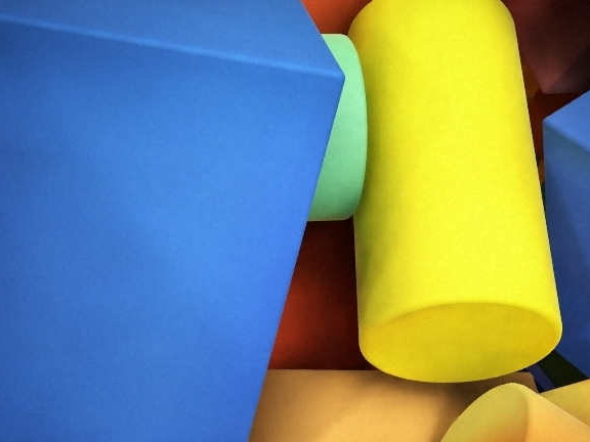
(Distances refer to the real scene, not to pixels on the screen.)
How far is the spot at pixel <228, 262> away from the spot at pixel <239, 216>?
0.8 cm

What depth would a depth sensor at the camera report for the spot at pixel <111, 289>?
15.3 cm

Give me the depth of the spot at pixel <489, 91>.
19.7 cm

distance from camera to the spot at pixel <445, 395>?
20.9 cm

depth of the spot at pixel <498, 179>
18.6 cm

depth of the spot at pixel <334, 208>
19.7 cm

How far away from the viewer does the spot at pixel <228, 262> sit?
15.4 cm

